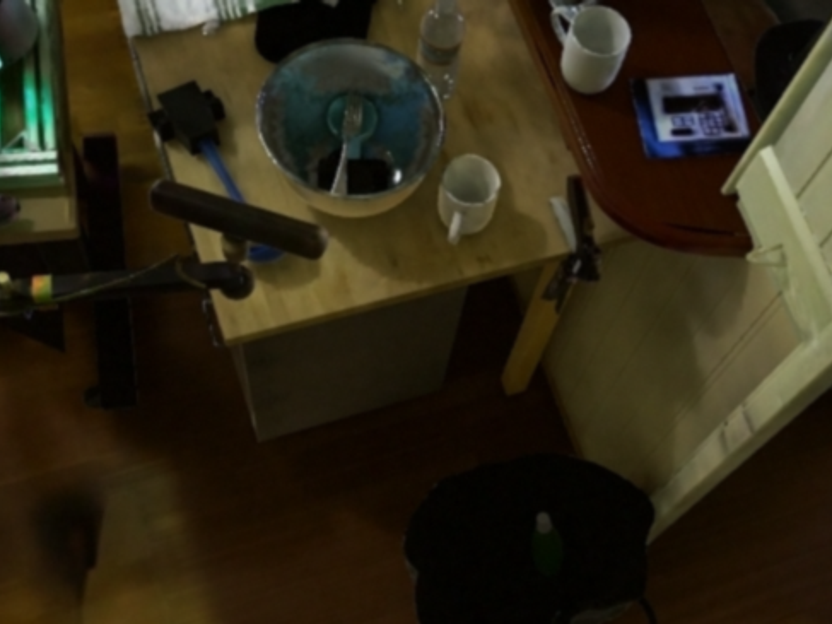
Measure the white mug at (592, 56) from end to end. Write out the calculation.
True span ≈ 11.4 cm
Edge pixels: (590, 7), (594, 93)
Span in the image = √((594 − 590)² + (93 − 7)²) = 86 px
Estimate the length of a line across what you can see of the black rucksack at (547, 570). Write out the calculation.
True span ≈ 45.2 cm
Edge pixels: (413, 598), (647, 551)
Span in the image = √((647 − 413)² + (598 − 551)²) = 239 px
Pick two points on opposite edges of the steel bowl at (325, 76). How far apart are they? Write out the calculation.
True span ≈ 26.4 cm
Edge pixels: (285, 58), (414, 187)
Span in the image = √((414 − 285)² + (187 − 58)²) = 182 px
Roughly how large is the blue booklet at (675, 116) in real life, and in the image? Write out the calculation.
True span ≈ 16.2 cm
Edge pixels: (637, 119), (744, 112)
Span in the image = √((744 − 637)² + (119 − 112)²) = 107 px
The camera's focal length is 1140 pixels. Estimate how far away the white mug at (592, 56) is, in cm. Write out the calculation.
Depth = focal length × true span / span in the image = 1140 × 11.4 / 86 = 151.1 cm
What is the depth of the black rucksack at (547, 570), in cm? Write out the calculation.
Depth = focal length × true span / span in the image = 1140 × 45.2 / 239 = 215.6 cm
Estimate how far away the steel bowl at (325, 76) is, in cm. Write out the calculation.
Depth = focal length × true span / span in the image = 1140 × 26.4 / 182 = 165.4 cm
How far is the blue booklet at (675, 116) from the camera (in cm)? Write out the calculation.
Depth = focal length × true span / span in the image = 1140 × 16.2 / 107 = 172.6 cm
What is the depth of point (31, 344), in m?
2.448
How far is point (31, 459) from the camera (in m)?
2.366
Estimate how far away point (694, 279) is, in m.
1.781
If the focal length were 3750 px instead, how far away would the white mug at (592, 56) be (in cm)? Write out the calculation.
Depth = focal length × true span / span in the image = 3750 × 11.4 / 86 = 497.1 cm
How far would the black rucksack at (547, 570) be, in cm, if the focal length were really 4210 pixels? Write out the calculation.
Depth = focal length × true span / span in the image = 4210 × 45.2 / 239 = 796.2 cm
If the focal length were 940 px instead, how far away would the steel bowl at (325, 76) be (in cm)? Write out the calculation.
Depth = focal length × true span / span in the image = 940 × 26.4 / 182 = 136.4 cm
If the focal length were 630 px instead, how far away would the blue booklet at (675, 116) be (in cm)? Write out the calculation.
Depth = focal length × true span / span in the image = 630 × 16.2 / 107 = 95.4 cm
